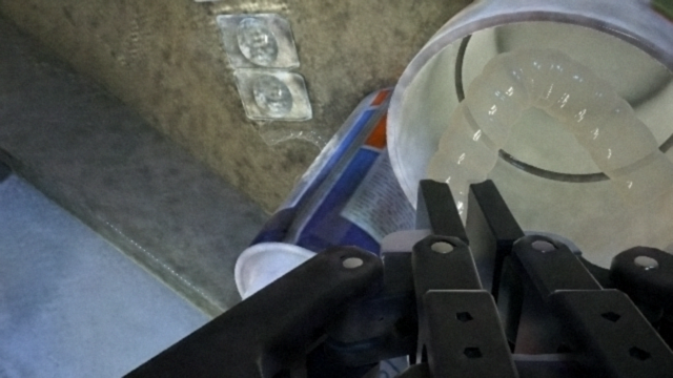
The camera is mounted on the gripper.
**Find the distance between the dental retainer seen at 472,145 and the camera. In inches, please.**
It's 6.4 in away.

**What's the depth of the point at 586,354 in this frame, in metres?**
0.095 m or so.

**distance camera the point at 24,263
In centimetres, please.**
The depth is 35.3 cm.

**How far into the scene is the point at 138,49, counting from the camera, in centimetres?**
Around 37.9 cm.

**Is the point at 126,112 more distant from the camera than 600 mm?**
No.

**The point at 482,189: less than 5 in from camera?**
No.

